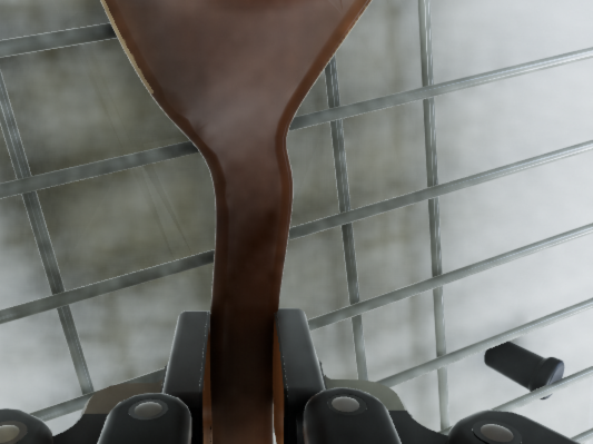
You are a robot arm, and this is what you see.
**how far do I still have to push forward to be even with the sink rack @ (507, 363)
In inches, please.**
2.7 in

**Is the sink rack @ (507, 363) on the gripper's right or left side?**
right

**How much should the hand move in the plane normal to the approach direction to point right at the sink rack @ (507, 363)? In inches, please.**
3.8 in to the right; 1.6 in down

